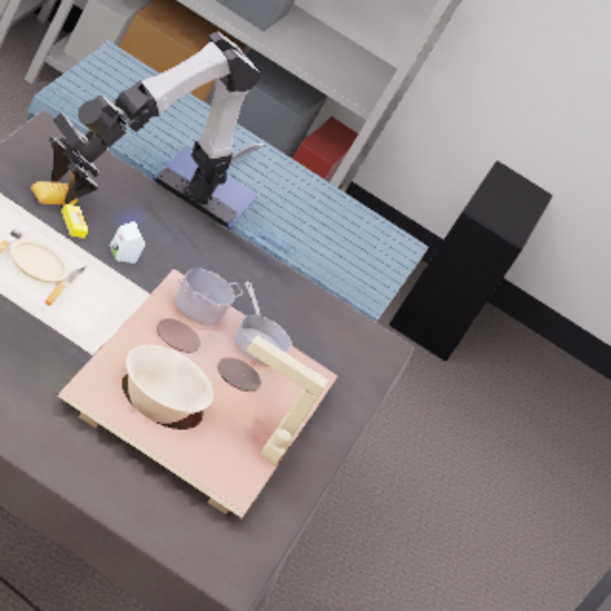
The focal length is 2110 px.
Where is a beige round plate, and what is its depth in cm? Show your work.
Location: (27, 251)
Opposite edges: (12, 244), (64, 278)
Size in the image = sqrt((64 - 12)^2 + (278 - 244)^2) = 62 px
True size: about 12.7 cm
Depth = focal length * true size / size in the image = 2110 * 12.7 / 62 = 432.2 cm
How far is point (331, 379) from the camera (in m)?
4.422
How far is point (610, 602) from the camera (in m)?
3.869
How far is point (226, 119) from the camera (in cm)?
465.6
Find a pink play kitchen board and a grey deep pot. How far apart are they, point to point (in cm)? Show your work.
Pink play kitchen board: pixel (239, 430), depth: about 413.2 cm
Grey deep pot: pixel (203, 306), depth: about 433.2 cm
Difference in the image plane: about 25.1 cm
Depth difference = 433.2 - 413.2 = 20.0 cm
Total distance = sqrt(difference in the image plane^2 + depth difference^2) = sqrt(25.1^2 + 20.0^2) = 32.1 cm
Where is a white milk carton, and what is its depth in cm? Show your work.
Location: (130, 249)
Opposite edges: (118, 227), (136, 261)
Size in the image = sqrt((136 - 118)^2 + (261 - 227)^2) = 38 px
True size: about 8.2 cm
Depth = focal length * true size / size in the image = 2110 * 8.2 / 38 = 455.3 cm
